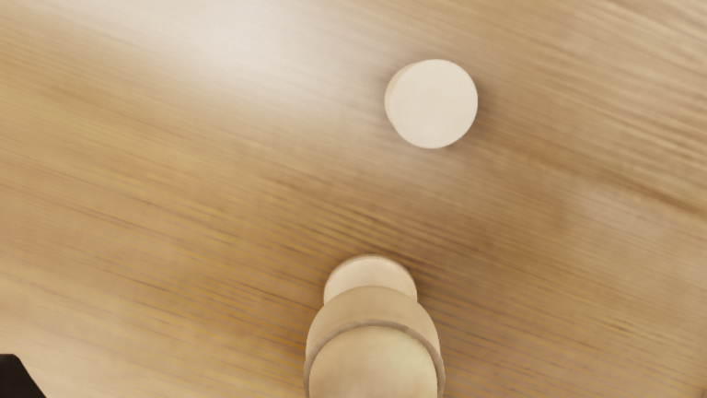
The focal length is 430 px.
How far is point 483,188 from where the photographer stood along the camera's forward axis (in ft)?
0.591

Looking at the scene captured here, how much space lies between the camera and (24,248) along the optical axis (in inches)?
7.53

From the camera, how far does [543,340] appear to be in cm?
19.9

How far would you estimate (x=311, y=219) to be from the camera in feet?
0.608

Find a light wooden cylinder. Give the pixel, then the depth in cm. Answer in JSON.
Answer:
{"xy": [418, 94], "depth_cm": 14.1}

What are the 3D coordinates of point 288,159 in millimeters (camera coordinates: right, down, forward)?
(-27, -16, 178)

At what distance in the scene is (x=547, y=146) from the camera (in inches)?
6.88

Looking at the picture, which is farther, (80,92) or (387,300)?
(80,92)

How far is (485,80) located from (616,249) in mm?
94

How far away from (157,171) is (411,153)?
106 millimetres

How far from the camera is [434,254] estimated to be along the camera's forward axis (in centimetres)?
18.9

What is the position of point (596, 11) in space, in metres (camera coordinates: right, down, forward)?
(0.091, -0.070, 0.161)

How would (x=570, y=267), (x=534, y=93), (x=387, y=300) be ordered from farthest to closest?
(x=570, y=267)
(x=534, y=93)
(x=387, y=300)

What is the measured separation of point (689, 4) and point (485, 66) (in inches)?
3.02

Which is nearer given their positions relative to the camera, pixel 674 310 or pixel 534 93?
pixel 534 93

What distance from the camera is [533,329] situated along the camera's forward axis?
198mm

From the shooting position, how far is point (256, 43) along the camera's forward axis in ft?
0.544

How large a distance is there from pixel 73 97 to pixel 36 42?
0.076ft
